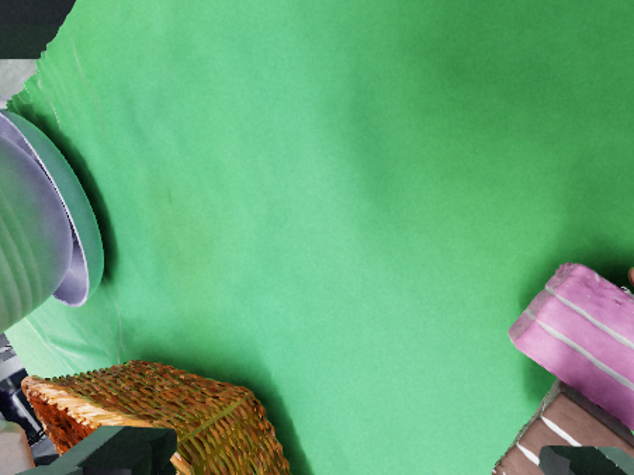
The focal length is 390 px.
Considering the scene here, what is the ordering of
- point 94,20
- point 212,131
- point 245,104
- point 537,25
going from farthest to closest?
point 94,20 → point 212,131 → point 245,104 → point 537,25

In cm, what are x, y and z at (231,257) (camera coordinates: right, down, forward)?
(-5.7, 1.4, 26.8)

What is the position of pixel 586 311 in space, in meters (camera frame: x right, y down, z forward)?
(0.084, 0.023, 0.114)

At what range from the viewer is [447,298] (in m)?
0.18

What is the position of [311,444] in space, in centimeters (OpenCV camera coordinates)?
(-0.3, 15.9, 29.4)

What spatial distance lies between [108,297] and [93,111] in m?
0.21

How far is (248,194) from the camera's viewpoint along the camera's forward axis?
0.23 meters

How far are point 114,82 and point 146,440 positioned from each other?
26.5cm

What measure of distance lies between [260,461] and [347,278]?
17.7 cm

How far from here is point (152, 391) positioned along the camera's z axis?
12.88 inches

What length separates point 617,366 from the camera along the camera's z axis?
110 mm

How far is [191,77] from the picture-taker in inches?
8.83

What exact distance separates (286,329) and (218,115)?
14.0 centimetres

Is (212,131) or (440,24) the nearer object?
(440,24)

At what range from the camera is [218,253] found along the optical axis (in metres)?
0.28

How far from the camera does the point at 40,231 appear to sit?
32.4 cm

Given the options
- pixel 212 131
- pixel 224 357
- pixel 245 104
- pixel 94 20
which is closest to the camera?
pixel 245 104

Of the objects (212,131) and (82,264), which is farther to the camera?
(82,264)

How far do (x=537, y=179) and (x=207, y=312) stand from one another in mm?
259

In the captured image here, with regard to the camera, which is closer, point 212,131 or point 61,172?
point 212,131

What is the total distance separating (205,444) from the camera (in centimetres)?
25.2

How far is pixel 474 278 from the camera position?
0.16m

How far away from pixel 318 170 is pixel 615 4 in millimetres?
128
